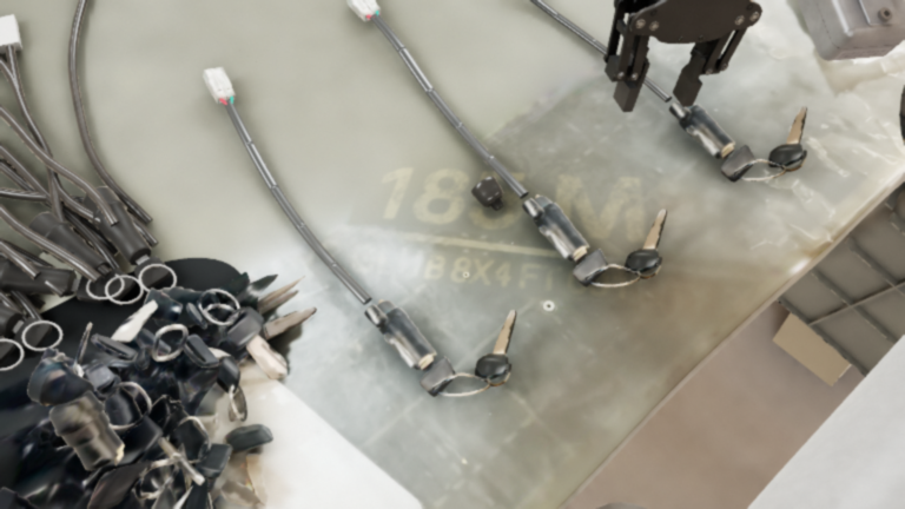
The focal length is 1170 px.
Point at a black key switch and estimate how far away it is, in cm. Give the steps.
Pixel: (383, 319)
Endpoints: (377, 305), (428, 366)
Span in the image = sqrt((428 - 377)^2 + (366 - 305)^2) = 80 px
Real span ≈ 5.1 cm
Depth = focal length * real span / span in the image = 1170 * 5.1 / 80 = 74.6 cm
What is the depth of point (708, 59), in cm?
72.9
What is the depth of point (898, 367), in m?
0.313
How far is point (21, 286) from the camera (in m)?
0.737
